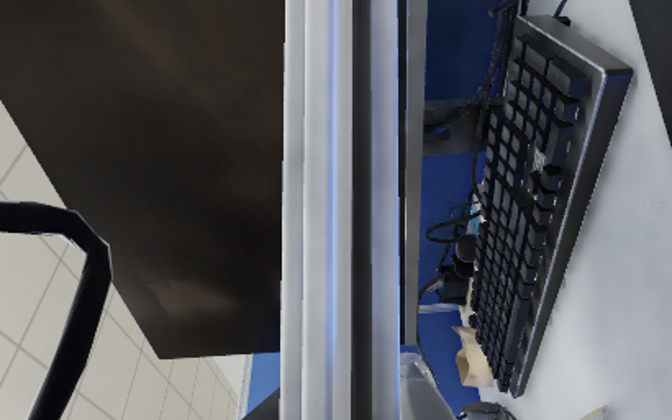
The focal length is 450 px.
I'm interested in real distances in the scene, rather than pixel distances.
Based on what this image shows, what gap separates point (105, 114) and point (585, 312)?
1.518 feet

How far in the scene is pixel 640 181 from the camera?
29.6cm

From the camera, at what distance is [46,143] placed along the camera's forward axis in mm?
450

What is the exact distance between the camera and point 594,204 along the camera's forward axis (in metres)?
0.36

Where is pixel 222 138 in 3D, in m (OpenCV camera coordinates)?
(-0.103, -0.065, 0.439)

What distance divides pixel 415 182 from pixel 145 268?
32.5 centimetres

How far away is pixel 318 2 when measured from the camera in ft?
0.21

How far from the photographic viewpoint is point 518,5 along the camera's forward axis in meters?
0.49

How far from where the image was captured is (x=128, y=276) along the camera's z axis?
1.814ft

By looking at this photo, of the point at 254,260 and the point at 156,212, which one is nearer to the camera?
the point at 156,212

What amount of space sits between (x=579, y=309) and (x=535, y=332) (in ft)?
0.27

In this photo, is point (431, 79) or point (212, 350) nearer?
point (431, 79)

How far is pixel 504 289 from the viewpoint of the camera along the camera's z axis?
0.49 meters

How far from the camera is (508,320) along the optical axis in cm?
49.4

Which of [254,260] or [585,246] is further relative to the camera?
[254,260]

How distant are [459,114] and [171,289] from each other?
1.289 ft

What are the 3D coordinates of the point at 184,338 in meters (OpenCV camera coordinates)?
(-0.200, 0.174, 0.623)

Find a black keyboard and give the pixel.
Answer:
(544,202)
